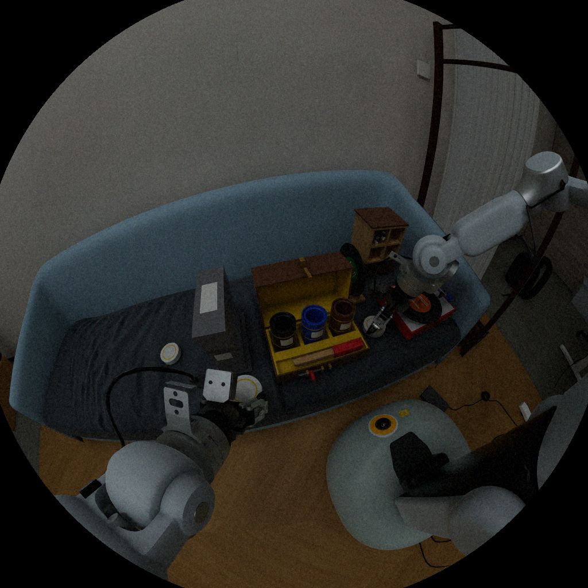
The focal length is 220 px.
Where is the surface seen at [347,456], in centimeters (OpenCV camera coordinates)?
(16.4, 50.2, 52.1)

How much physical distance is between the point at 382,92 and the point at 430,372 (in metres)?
1.333

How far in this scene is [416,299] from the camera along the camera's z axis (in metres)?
0.630

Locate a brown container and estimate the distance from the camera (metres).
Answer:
[335, 327], 0.557 metres

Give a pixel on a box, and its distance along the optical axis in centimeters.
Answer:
(237, 365), 50.8 centimeters

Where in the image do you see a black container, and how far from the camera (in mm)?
(283, 341), 513 mm

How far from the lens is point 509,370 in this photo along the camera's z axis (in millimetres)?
776

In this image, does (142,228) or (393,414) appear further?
(142,228)

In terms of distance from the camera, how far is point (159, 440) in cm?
16.1

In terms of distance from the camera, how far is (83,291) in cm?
68.9

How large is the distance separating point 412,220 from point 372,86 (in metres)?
0.626

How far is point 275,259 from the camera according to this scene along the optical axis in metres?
0.915

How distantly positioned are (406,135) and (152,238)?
123.8cm

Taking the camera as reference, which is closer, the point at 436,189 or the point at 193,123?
the point at 193,123

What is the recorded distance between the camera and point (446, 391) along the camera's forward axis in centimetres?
79.6

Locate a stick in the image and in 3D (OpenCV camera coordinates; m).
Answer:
(358, 344), at (0.165, 0.129, 0.527)

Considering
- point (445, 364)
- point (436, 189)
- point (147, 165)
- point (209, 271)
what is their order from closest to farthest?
point (209, 271)
point (147, 165)
point (445, 364)
point (436, 189)

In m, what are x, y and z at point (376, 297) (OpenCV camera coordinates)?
(0.213, 0.010, 0.528)

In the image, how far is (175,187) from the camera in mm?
698

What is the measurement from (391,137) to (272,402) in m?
1.169

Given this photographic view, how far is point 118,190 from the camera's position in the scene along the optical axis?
1.973ft
